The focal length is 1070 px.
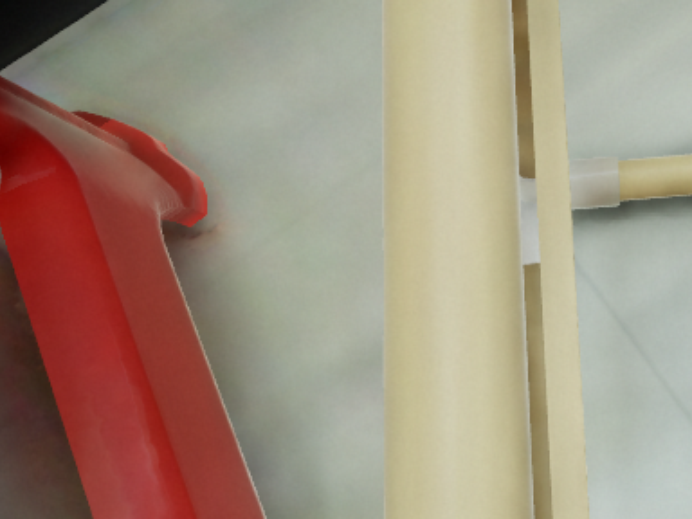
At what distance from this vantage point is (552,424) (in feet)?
0.57

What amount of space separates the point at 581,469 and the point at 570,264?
0.113 feet

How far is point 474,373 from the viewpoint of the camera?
0.12 meters

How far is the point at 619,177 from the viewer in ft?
1.48

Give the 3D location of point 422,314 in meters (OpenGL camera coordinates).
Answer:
(0.009, -0.006, -0.124)

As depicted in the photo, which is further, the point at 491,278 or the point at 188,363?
the point at 188,363

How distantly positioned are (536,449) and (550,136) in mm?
266

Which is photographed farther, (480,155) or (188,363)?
(188,363)

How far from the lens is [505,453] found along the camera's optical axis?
119 mm

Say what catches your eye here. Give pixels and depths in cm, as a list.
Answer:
- wooden slat shelf rack [460,161]: 12.8 cm
- red plastic stool [87,282]: 35.5 cm

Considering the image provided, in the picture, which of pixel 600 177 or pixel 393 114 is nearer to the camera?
pixel 393 114

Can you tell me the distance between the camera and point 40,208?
364mm

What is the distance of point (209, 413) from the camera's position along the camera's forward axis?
381 mm

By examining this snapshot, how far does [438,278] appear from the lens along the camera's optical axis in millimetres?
124

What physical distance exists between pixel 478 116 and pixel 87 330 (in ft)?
0.80

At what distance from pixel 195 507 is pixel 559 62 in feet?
0.67

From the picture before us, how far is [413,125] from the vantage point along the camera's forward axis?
0.13 m

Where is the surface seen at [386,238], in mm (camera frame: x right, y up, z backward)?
(5, 3, -132)
